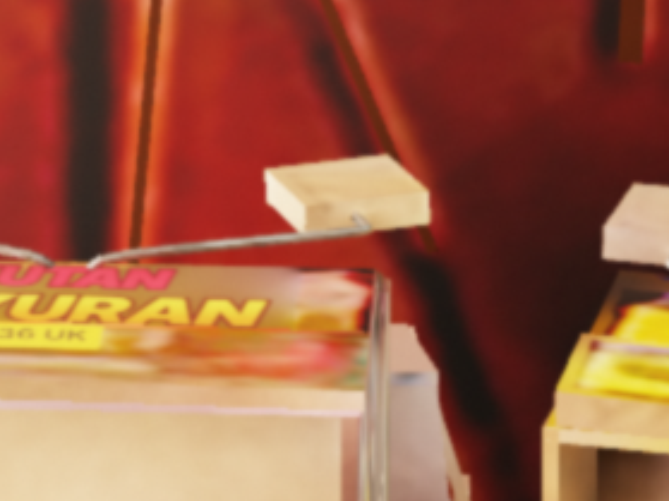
How far into the scene is the spot at (202, 358), counting from the camera? A rough figure will do. Tell me briefly. Answer: Along the camera's viewing axis, the spot at (202, 358) is 1.1 metres out.
The spot at (5, 73) is how far from the camera? A rough figure will do. Tell me briefly. Answer: In camera coordinates, the spot at (5, 73) has a depth of 1.3 metres.
Find the depth of the spot at (507, 403). A rough figure will do. Tell me briefly. Answer: From where the picture was taken, the spot at (507, 403) is about 1.3 metres away.
In this picture, how far from the camera is the spot at (298, 58)? A rough figure will do. Tell me briefly. Answer: In camera coordinates, the spot at (298, 58) has a depth of 1.3 metres.
